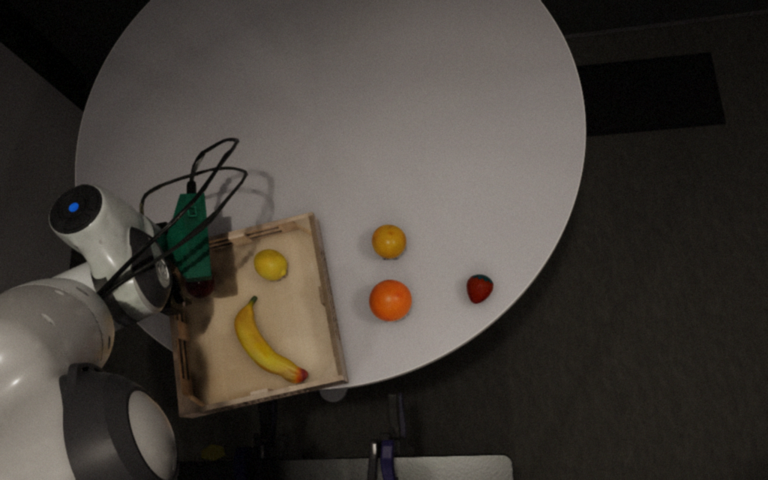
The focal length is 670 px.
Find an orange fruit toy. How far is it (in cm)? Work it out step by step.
Location: (397, 306)
Opposite edges: (369, 300), (411, 300)
Apparent size = 411 - 369 = 42 px
True size ≈ 7.2 cm
Depth = focal length * true size / apparent size = 670 * 7.2 / 42 = 114.9 cm
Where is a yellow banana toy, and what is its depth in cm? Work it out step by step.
Location: (264, 352)
Opposite edges: (241, 309), (290, 382)
Apparent size = sqrt((290 - 241)^2 + (382 - 309)^2) = 88 px
True size ≈ 15.6 cm
Depth = focal length * true size / apparent size = 670 * 15.6 / 88 = 118.8 cm
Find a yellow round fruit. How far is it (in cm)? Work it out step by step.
Location: (385, 238)
Opposite edges: (372, 241), (406, 241)
Apparent size = 406 - 372 = 34 px
True size ≈ 6.0 cm
Depth = focal length * true size / apparent size = 670 * 6.0 / 34 = 118.2 cm
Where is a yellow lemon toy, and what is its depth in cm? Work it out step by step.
Location: (273, 266)
Opposite edges: (254, 264), (287, 264)
Apparent size = 287 - 254 = 33 px
True size ≈ 5.7 cm
Depth = focal length * true size / apparent size = 670 * 5.7 / 33 = 115.7 cm
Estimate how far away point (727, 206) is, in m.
1.880
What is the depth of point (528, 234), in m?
1.168
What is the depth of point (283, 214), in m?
1.243
